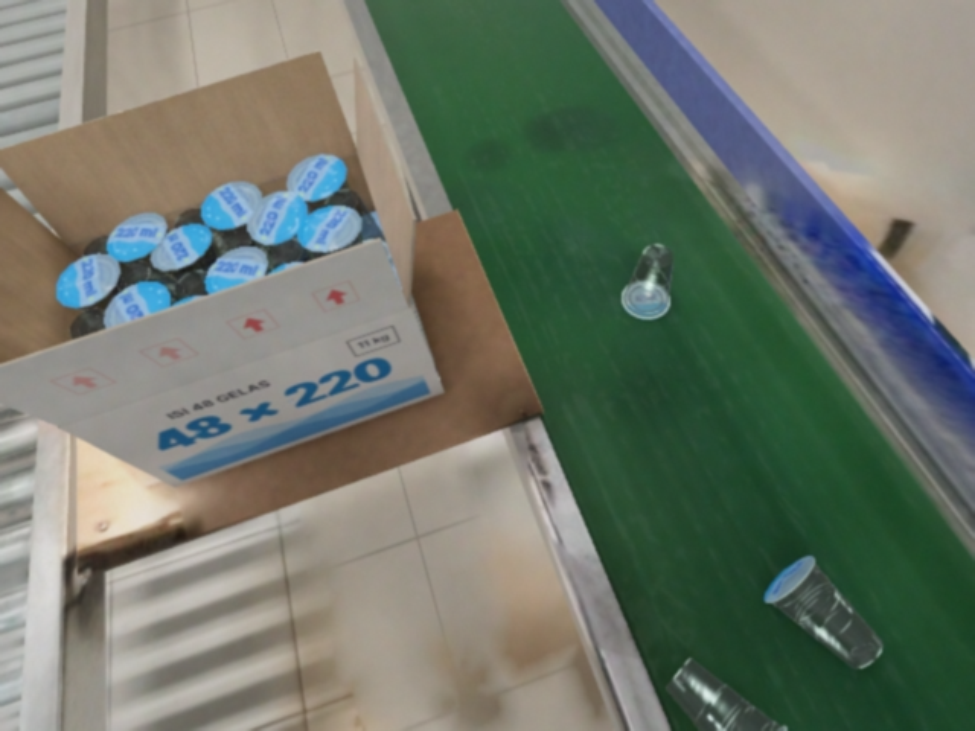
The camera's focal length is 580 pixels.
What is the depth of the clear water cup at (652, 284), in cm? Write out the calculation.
Physical size ≈ 9.9 cm
Edge pixels: (636, 317), (670, 249)
Size in the image = √((670 - 636)² + (317 - 249)²) = 76 px
Distance from the camera = focal length × physical size / size in the image = 580 × 9.9 / 76 = 75.6 cm
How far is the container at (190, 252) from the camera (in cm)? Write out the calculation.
Physical size ≈ 35.9 cm
Edge pixels: (144, 103), (254, 459)
Size in the image = √((254 - 144)² + (459 - 103)²) = 373 px
Distance from the camera = focal length × physical size / size in the image = 580 × 35.9 / 373 = 55.8 cm
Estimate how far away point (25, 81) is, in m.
1.102
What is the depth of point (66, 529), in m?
0.632
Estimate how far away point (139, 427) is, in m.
0.529
